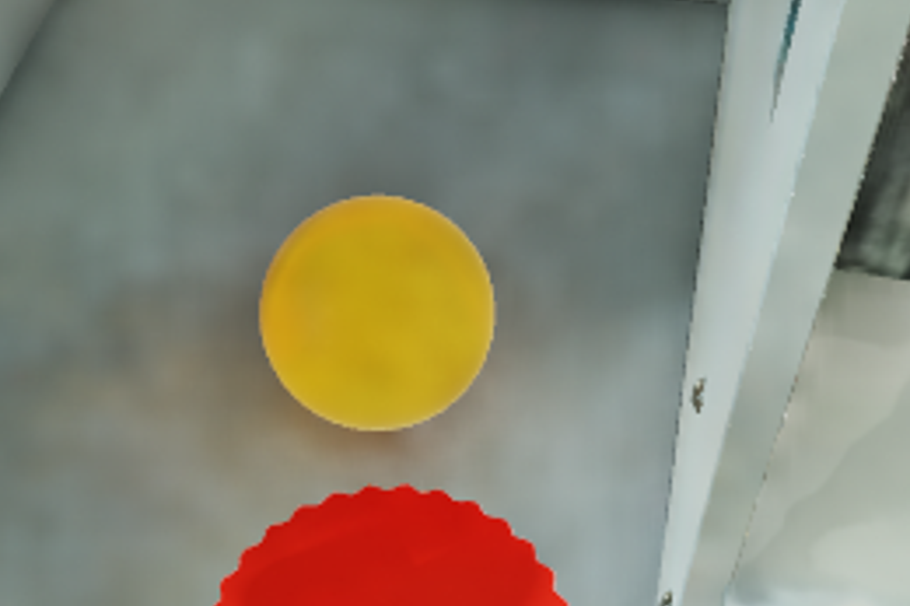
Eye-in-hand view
**Does the ball fit in 4 inches of space side to side?**
yep

**Depth of the ball from the viewer? Round it.**
~14 inches

